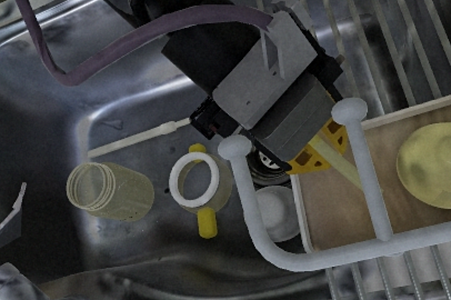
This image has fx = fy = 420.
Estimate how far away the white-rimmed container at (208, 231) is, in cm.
57.7
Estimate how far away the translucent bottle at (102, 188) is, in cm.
57.1
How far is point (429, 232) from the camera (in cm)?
13.7
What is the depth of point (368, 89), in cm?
56.6
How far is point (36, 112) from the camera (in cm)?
61.7
